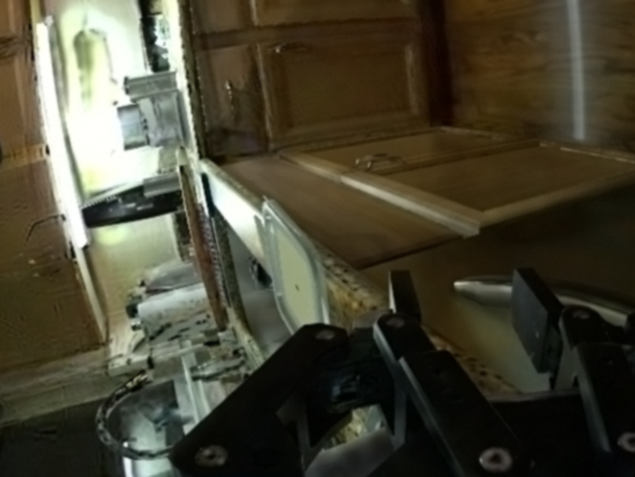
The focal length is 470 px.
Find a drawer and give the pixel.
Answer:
[237,94]

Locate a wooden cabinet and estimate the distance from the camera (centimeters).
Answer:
(219, 12), 121.6 centimeters

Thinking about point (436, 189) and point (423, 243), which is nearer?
point (423, 243)

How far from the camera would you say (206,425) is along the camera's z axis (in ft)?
0.28

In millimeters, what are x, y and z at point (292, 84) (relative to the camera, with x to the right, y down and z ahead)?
(-81, -461, 1362)

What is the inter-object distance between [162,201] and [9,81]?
703 mm

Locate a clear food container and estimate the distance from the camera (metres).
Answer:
(280, 254), 0.575 metres

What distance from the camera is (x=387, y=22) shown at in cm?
142.2

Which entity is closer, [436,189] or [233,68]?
[436,189]

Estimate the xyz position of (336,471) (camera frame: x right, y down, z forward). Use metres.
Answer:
(0.009, 0.133, 0.248)

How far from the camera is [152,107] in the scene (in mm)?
1517

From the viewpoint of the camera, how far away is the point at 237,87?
1.30 metres

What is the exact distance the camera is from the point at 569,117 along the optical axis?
1.12 metres

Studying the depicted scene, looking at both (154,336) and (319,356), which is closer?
(319,356)

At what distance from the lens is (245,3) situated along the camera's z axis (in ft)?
4.11

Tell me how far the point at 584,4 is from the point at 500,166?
546 millimetres

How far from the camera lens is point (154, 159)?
1.84 meters

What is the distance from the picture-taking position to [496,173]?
824mm

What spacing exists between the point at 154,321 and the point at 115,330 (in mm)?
426

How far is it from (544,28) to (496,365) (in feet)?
3.79

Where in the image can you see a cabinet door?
[366, 73]
